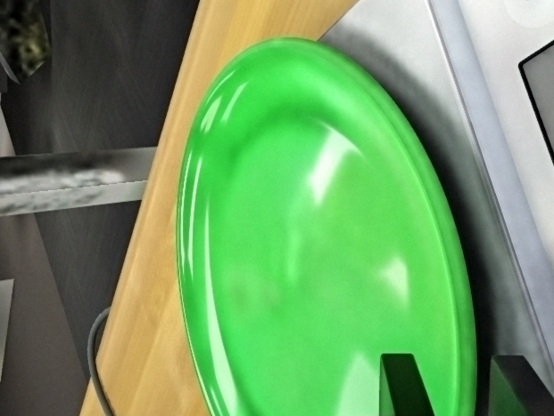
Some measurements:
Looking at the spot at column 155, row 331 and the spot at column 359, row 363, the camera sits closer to the spot at column 359, row 363.
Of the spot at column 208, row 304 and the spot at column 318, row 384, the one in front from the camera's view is the spot at column 318, row 384.
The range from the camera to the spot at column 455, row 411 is 17.6 centimeters.
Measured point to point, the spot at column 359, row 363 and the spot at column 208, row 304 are 10.7 centimeters apart.
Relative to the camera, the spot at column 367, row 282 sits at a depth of 21.2 centimeters.
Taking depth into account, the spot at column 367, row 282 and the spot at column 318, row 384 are 4.7 centimeters apart.
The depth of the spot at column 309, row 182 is 23.3 centimeters.
